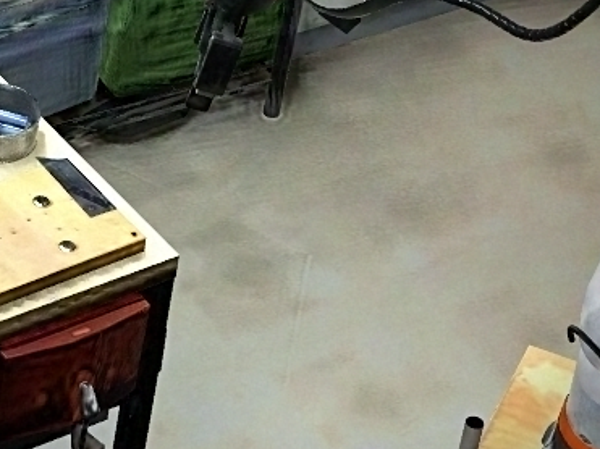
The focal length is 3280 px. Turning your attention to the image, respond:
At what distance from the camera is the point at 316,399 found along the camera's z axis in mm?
4401

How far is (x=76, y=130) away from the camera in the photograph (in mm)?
4652

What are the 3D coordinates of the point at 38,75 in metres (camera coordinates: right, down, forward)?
(-0.365, -0.209, 4.568)

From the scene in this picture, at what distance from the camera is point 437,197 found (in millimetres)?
4779

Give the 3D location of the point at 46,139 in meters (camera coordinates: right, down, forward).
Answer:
(-0.253, -0.085, 3.270)

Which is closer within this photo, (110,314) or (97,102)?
(110,314)

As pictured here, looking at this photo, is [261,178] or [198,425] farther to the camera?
[261,178]

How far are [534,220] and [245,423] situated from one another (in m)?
0.652

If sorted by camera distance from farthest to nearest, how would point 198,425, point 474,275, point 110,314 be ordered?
point 474,275 > point 198,425 > point 110,314

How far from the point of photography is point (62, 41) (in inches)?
179.48

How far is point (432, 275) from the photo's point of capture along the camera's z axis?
4639mm

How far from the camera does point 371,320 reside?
4544mm

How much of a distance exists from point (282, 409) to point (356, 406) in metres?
0.103

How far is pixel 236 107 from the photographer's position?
4.880 metres

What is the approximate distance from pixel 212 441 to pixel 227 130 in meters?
0.676

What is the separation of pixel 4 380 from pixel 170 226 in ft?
5.146

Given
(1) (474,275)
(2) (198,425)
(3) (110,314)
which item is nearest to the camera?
(3) (110,314)

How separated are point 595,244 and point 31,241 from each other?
1.769 metres

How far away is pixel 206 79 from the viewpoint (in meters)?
2.900

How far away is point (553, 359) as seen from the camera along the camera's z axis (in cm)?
337.5

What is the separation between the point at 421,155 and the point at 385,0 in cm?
213.4

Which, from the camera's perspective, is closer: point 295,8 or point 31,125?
point 31,125

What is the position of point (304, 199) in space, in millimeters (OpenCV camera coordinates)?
(7, -36, 4732)
